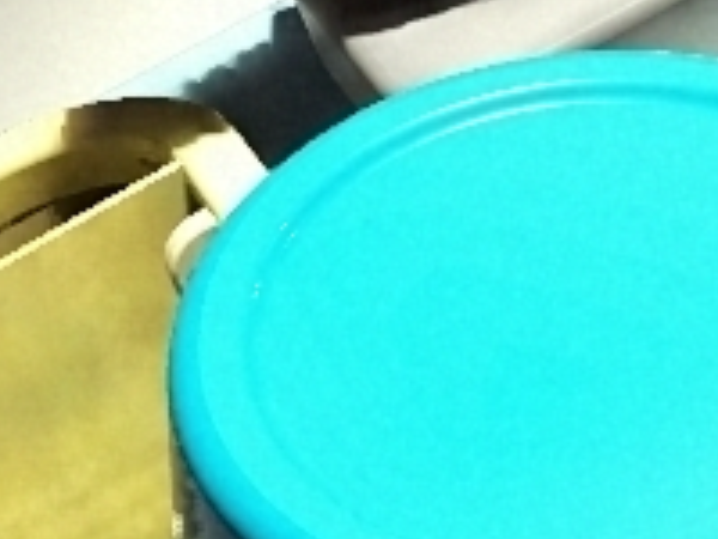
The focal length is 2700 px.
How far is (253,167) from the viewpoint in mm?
301

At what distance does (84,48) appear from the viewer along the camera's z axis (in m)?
0.557

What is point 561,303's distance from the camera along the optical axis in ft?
0.310

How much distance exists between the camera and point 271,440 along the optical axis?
9.1 cm

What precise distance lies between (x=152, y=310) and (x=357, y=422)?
0.224 meters

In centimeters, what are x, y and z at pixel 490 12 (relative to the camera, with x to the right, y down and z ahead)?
(1.4, -2.8, 28.9)

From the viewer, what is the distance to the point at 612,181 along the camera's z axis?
0.325 feet

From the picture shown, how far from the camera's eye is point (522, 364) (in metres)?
0.093

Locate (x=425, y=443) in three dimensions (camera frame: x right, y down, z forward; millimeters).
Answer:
(2, 6, 90)

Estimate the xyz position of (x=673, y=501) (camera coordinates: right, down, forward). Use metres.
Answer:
(0.010, 0.008, 0.087)

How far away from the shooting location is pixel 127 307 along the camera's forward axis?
31.2 centimetres

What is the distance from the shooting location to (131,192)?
12.09 inches

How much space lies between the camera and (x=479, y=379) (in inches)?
3.63
